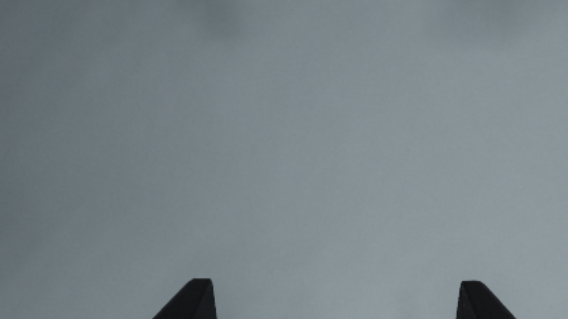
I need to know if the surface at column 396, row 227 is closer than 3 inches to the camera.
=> nope
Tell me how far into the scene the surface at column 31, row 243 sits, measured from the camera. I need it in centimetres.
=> 16.0 centimetres
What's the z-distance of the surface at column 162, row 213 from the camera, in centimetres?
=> 15.4 centimetres
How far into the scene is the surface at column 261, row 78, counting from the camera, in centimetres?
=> 13.8 centimetres
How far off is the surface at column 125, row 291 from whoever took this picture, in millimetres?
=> 164 millimetres
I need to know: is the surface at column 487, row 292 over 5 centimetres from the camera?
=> yep
